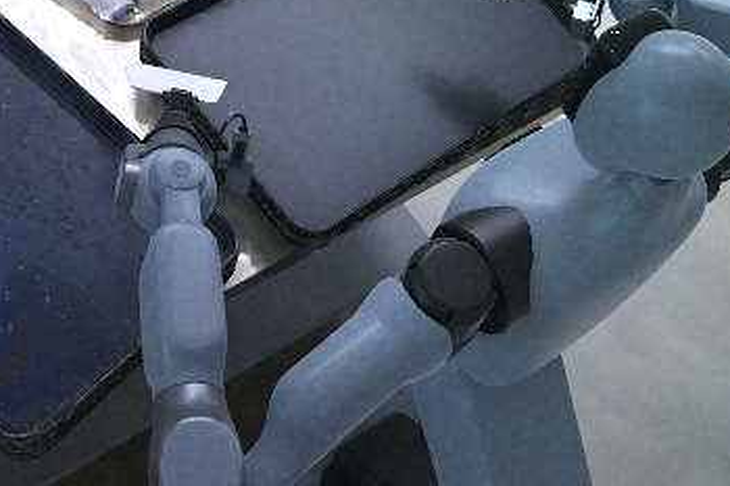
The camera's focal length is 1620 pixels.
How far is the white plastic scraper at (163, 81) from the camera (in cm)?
205.4
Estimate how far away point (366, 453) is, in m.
2.50
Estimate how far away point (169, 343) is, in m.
1.60
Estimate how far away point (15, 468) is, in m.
2.54
